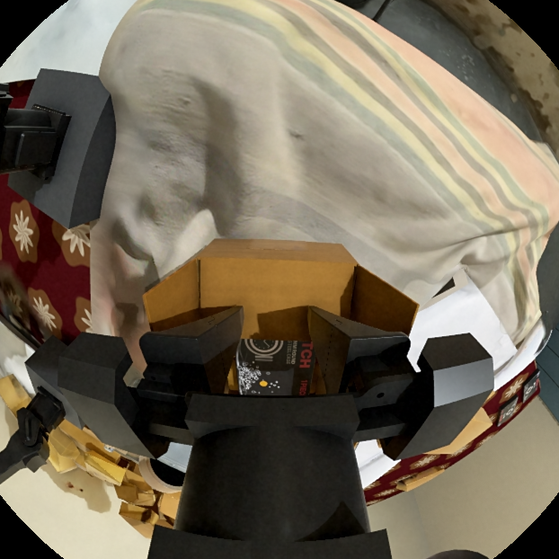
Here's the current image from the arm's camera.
### The surface at x=360, y=330 — depth?
roughly 9.7 cm

### What is the distance between the camera and the surface at x=226, y=102?
roughly 13.0 cm

### camera to the surface at x=218, y=524 longer than camera to the surface at x=61, y=276? Return a boolean.
false

### Looking at this photo, what's the depth of the surface at x=430, y=305?
roughly 28.8 cm

### Can you estimate how far the surface at x=61, y=276 is from the surface at x=360, y=330?
roughly 49.1 cm

### Compared with the surface at x=189, y=377, is the surface at x=360, y=92 farther from the camera? Return a boolean.
true

